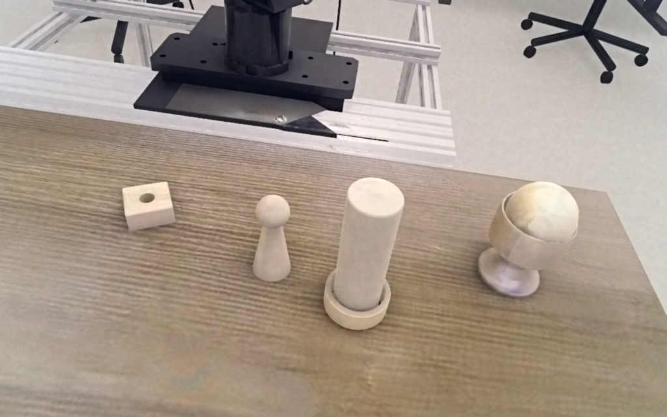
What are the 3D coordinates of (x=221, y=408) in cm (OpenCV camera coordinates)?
(-5.7, 10.2, 24.2)

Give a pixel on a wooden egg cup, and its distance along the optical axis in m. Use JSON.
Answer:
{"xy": [509, 251], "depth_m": 0.289}

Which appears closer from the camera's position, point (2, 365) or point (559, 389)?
point (2, 365)

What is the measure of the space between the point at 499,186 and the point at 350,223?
8.23 inches

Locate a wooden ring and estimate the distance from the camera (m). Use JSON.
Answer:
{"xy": [341, 315], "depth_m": 0.275}

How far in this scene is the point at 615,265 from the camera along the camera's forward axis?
344mm

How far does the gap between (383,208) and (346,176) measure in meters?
0.161

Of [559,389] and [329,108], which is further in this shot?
[329,108]

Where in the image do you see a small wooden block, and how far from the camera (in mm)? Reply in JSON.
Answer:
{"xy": [157, 204], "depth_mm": 320}

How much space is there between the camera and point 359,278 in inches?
10.12

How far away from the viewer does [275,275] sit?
0.983 feet

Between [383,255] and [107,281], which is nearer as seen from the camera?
[383,255]

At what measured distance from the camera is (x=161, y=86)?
46.0 cm

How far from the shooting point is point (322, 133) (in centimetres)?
43.3

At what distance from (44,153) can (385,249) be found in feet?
0.946

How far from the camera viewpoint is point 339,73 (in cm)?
47.1

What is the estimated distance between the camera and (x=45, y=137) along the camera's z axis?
38.3 cm

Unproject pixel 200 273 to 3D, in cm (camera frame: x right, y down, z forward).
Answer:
(-8.4, 4.1, 30.1)

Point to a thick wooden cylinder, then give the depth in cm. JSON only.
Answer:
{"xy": [361, 285], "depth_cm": 26.1}

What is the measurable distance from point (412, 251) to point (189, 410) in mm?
175

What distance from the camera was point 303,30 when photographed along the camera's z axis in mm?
585
